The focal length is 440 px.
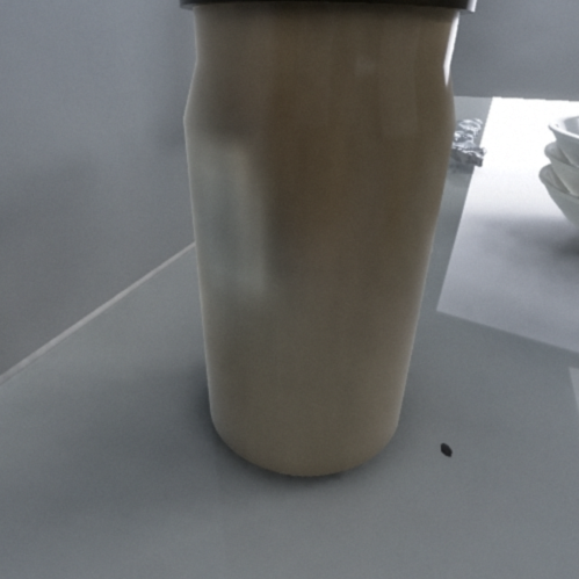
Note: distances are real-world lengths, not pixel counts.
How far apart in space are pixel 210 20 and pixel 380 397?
0.083 meters

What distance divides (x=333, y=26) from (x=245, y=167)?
25mm

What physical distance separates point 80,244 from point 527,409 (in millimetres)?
162

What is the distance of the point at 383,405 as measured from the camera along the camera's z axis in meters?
0.106

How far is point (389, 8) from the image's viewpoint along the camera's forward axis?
0.066 meters

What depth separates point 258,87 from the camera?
0.234 feet

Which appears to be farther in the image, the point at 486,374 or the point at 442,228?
the point at 442,228

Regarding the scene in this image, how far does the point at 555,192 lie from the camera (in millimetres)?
227

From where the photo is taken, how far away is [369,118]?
7.0 cm

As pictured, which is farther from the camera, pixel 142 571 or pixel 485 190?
pixel 485 190

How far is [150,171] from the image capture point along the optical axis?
0.637 feet

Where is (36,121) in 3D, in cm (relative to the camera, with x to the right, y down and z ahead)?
(-7.8, -5.2, 13.8)

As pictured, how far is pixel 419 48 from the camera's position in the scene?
0.071 metres

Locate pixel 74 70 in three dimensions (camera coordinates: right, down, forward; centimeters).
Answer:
(-7.1, -7.3, 14.8)

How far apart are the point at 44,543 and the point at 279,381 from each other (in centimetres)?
6.3

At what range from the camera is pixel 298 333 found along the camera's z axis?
8.8 cm

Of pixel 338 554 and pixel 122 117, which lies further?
pixel 122 117

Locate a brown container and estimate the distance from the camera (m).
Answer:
(305, 238), 0.079 m
